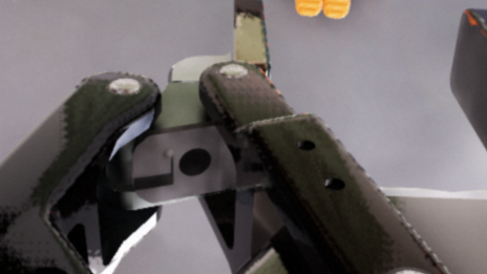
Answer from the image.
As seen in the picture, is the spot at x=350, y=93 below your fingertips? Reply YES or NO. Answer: YES.
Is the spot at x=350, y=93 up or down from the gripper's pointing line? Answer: For pointing at the spot at x=350, y=93, the required vertical shift in the gripper frame is down.
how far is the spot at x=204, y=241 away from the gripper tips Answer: The straight-line distance between the gripper tips and the spot at x=204, y=241 is 12.6 centimeters.
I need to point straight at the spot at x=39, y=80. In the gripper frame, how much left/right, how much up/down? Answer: The in-plane displacement from the gripper axis to the spot at x=39, y=80 amounts to 9.5 centimeters to the left and 4.0 centimeters down.
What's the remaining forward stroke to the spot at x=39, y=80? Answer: The along-axis distance from the fingertips to the spot at x=39, y=80 works out to 5.1 centimeters.
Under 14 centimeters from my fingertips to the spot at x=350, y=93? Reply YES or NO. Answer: YES
